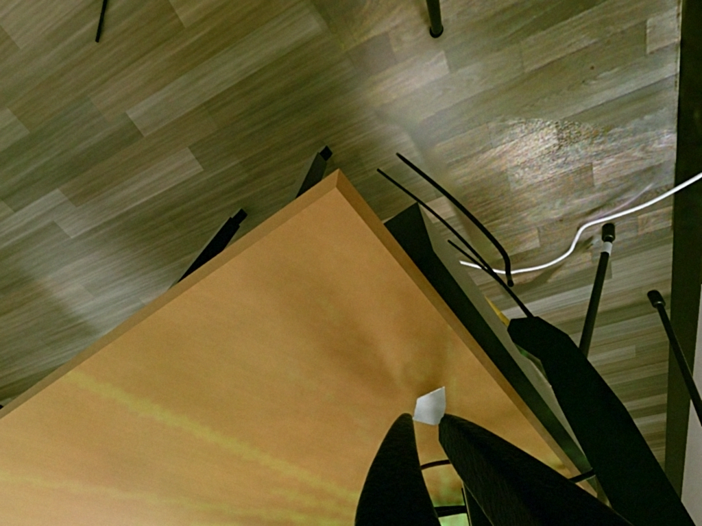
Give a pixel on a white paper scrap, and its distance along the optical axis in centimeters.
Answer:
(428, 409), 13.7 centimeters

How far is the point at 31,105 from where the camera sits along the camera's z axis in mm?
834

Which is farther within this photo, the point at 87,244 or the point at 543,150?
the point at 87,244

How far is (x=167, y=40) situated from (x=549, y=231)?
1075 mm

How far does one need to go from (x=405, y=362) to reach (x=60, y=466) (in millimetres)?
214

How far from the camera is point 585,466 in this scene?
22.3 cm

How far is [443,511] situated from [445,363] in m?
0.124

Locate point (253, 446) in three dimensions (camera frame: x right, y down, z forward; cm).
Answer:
(-5.3, 9.9, 18.1)

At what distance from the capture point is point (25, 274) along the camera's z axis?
3.704ft

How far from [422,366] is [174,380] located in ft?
0.364

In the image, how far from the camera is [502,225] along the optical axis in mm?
955

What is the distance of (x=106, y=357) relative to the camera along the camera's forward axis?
145mm

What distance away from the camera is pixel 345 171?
890 millimetres

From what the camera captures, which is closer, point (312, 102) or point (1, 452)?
point (1, 452)

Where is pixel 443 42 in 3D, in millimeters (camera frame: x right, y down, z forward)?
(199, -476, 727)

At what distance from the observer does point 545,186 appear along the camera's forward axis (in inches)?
34.97

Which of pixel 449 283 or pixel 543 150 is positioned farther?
pixel 543 150

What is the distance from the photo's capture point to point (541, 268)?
1.025 metres
